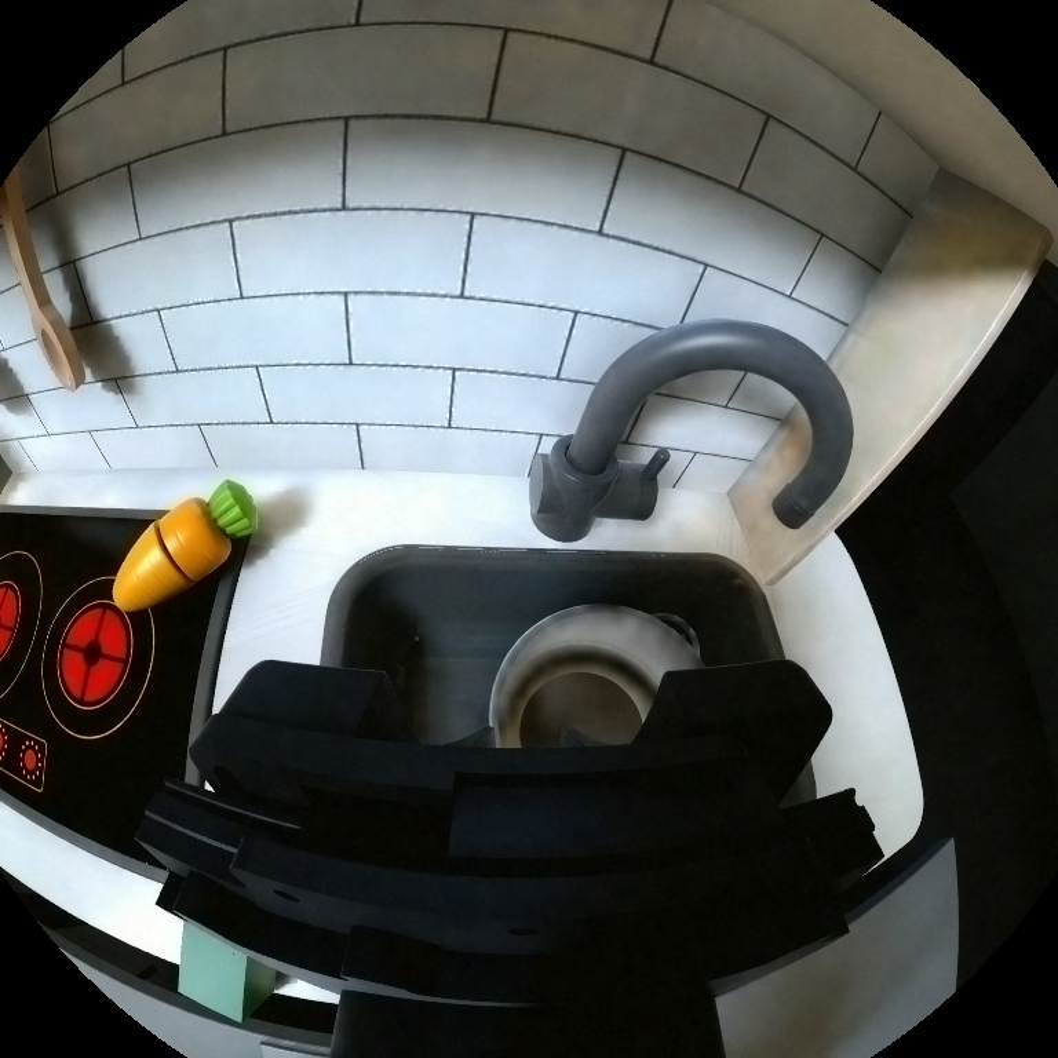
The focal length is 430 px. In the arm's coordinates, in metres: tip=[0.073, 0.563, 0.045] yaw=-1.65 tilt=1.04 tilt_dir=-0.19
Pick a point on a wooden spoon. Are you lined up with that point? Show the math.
Wooden spoon: pixel (72, 362)
Where the gripper would land if lowered straight down: (500, 756)
Error right in the picture ~ -0.234 m
Error up in the picture ~ 0.106 m
Picture right, in the arm's axes = (cos(yaw), sin(yaw)) = (cos(-1.65), sin(-1.65)) = (-0.079, -0.997)
Picture up, in the arm's axes = (-sin(yaw), cos(yaw)) = (0.997, -0.079)
Move = error right * picture right + error up * picture up = -0.234 * (-0.079, -0.997) + 0.106 * (0.997, -0.079) = (0.124, 0.225) m
Target = tip + move = (0.073, 0.563) + (0.124, 0.225) = (0.197, 0.788) m
Distance to move = sqrt(0.124**2 + 0.225**2) = 0.257 m
Lined up (within 0.02 m)? 0.257 >= 0.02, so no
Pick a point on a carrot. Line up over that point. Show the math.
Carrot: pixel (149, 573)
Where the gripper would land if lowered straight down: (500, 756)
Error right in the picture ~ -0.174 m
Error up in the picture ~ 0.042 m
Picture right, in the arm's axes = (cos(yaw), sin(yaw)) = (cos(-1.65), sin(-1.65)) = (-0.079, -0.997)
Picture up, in the arm's axes = (-sin(yaw), cos(yaw)) = (0.997, -0.079)
Move = error right * picture right + error up * picture up = -0.174 * (-0.079, -0.997) + 0.042 * (0.997, -0.079) = (0.056, 0.170) m
Target = tip + move = (0.073, 0.563) + (0.056, 0.170) = (0.129, 0.733) m
Distance to move = sqrt(0.056**2 + 0.170**2) = 0.179 m
Already lined up (within 0.02 m)? 0.179 >= 0.02, so no
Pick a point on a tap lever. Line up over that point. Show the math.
Tap lever: pixel (649, 478)
Where the gripper would land if lowered straight down: (500, 756)
Error right in the picture ~ 0.061 m
Error up in the picture ~ 0.121 m
Picture right, in the arm's axes = (cos(yaw), sin(yaw)) = (cos(-1.65), sin(-1.65)) = (-0.079, -0.997)
Picture up, in the arm's axes = (-sin(yaw), cos(yaw)) = (0.997, -0.079)
Move = error right * picture right + error up * picture up = 0.061 * (-0.079, -0.997) + 0.121 * (0.997, -0.079) = (0.116, -0.070) m
Target = tip + move = (0.073, 0.563) + (0.116, -0.070) = (0.189, 0.493) m
Distance to move = sqrt(0.116**2 + (-0.070)**2) = 0.135 m
Already lined up (within 0.02 m)? 0.135 >= 0.02, so no
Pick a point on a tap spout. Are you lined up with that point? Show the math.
Tap spout: pixel (631, 367)
Where the gripper would land if lowered straight down: (500, 756)
Error right in the picture ~ 0.025 m
Error up in the picture ~ 0.113 m
Picture right, in the arm's axes = (cos(yaw), sin(yaw)) = (cos(-1.65), sin(-1.65)) = (-0.079, -0.997)
Picture up, in the arm's axes = (-sin(yaw), cos(yaw)) = (0.997, -0.079)
Move = error right * picture right + error up * picture up = 0.025 * (-0.079, -0.997) + 0.113 * (0.997, -0.079) = (0.111, -0.034) m
Target = tip + move = (0.073, 0.563) + (0.111, -0.034) = (0.184, 0.529) m
Distance to move = sqrt(0.111**2 + (-0.034)**2) = 0.116 m
Lined up (within 0.02 m)? 0.116 >= 0.02, so no
